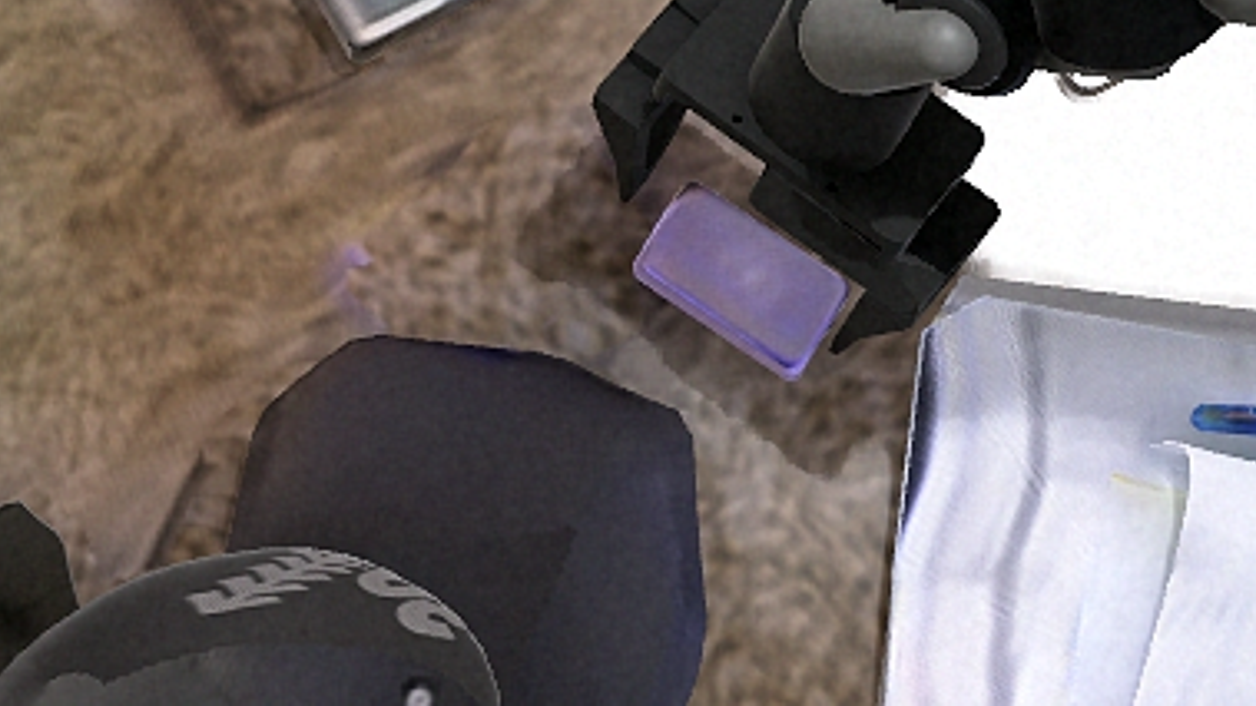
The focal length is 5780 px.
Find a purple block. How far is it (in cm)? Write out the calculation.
Location: (730, 280)
Edges: (656, 223), (825, 335)
Span in pixels = √((825 - 656)² + (335 - 223)²) = 203 px
Real span ≈ 7.2 cm
Depth = focal length · real span / span in pixels = 5780 · 7.2 / 203 = 205.0 cm
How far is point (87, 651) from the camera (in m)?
1.952
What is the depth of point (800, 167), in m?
1.959
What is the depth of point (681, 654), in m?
2.024
